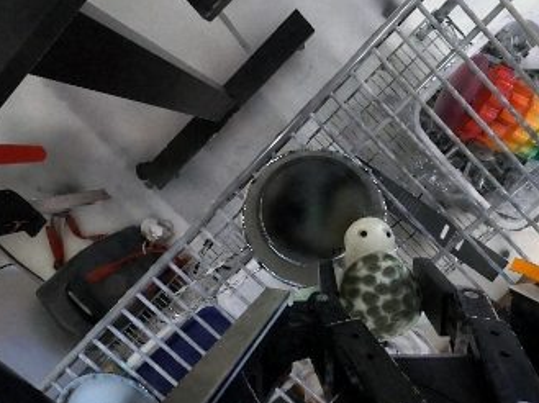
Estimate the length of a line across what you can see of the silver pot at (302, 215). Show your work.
Actual size ≈ 15.0 cm
Edge pixels: (201, 306), (358, 163)
Apparent size = sqrt((358 - 201)^2 + (306 - 163)^2) = 212 px
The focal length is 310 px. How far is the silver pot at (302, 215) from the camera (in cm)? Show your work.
Distance from the camera = focal length * actual size / apparent size = 310 * 15.0 / 212 = 21.9 cm
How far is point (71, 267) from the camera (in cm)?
90.2
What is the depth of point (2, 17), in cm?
17.9
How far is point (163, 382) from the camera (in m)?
0.708
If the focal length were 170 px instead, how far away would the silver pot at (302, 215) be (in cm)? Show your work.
Distance from the camera = focal length * actual size / apparent size = 170 * 15.0 / 212 = 12.0 cm
